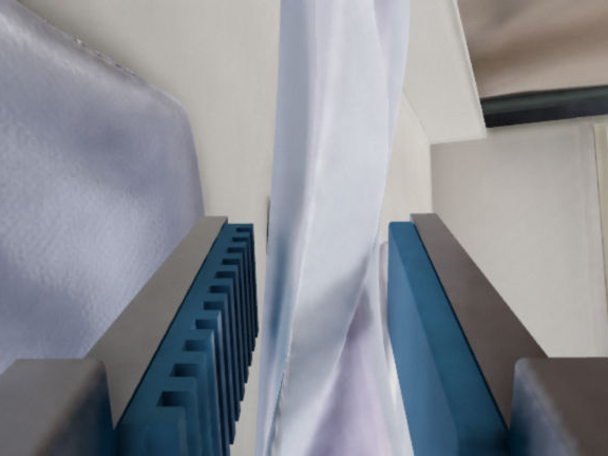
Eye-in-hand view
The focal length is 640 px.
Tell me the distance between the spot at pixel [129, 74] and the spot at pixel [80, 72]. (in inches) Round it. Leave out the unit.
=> 1
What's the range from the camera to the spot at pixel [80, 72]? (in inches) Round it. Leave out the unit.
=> 9
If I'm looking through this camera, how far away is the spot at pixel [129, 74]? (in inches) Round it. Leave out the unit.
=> 10
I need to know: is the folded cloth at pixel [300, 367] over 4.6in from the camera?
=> No
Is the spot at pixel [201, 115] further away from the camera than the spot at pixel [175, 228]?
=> Yes
